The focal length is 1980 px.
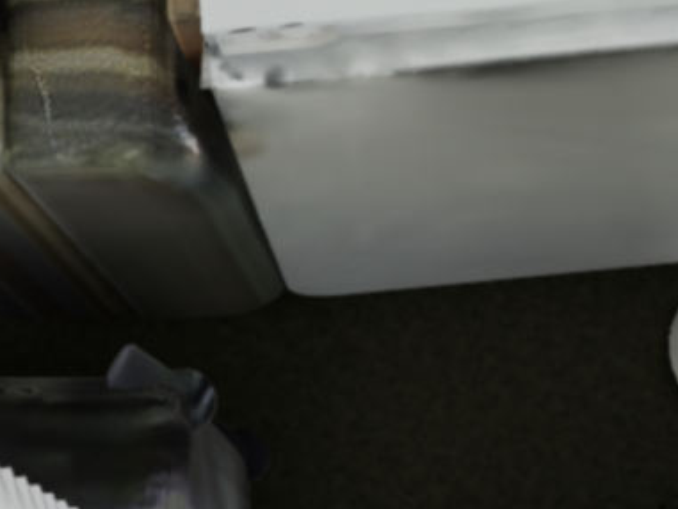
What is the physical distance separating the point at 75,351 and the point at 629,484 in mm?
597

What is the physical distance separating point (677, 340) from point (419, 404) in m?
0.277

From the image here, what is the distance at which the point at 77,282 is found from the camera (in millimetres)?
1898

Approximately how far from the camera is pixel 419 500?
205.1cm

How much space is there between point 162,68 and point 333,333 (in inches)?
24.19

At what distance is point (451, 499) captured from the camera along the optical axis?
6.724 feet

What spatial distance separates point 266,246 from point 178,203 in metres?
0.299

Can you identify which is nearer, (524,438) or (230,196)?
(230,196)

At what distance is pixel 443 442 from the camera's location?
206.4 centimetres

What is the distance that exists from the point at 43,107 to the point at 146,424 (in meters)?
0.274

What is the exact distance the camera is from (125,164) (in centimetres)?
151.1

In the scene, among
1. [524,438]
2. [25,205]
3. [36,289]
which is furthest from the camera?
[524,438]

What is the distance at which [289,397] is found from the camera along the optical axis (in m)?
2.088

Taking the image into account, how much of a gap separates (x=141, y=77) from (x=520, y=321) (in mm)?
693

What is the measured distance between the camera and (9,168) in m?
1.523

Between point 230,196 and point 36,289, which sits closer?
point 230,196

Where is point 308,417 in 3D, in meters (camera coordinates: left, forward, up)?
(0.031, 2.082, -0.169)

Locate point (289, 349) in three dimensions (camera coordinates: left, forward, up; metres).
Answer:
(0.052, 2.101, -0.100)

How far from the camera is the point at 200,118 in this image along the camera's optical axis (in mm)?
1583

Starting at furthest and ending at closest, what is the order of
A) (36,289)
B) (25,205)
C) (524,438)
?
(524,438) → (36,289) → (25,205)

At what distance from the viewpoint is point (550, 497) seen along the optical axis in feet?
6.699

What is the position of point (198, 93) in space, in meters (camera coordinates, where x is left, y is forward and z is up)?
(0.113, 1.594, 0.129)

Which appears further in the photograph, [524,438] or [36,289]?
[524,438]
